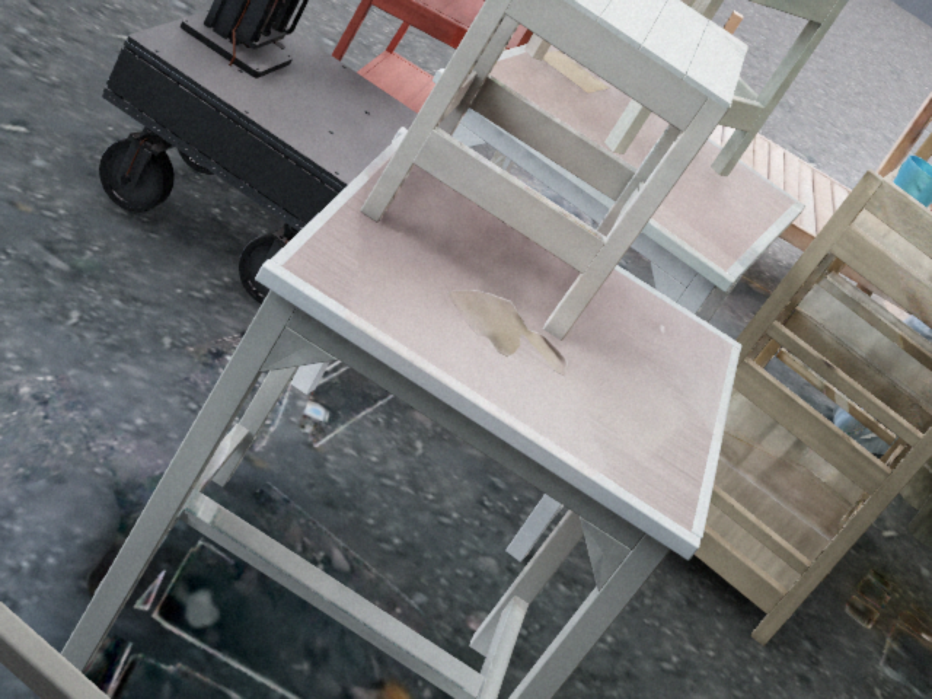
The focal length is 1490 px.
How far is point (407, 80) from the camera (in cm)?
395.8
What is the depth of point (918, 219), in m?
2.581
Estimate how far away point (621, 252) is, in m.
1.850
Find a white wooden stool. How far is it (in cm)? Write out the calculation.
Location: (685, 82)
Edges: (449, 61), (665, 199)
Apparent span = √((665 − 449)² + (199 − 61)²) = 256 px
Actual span ≈ 31.0 cm
Distance from the camera = focal length × actual span / apparent span = 1490 × 31.0 / 256 = 180.4 cm
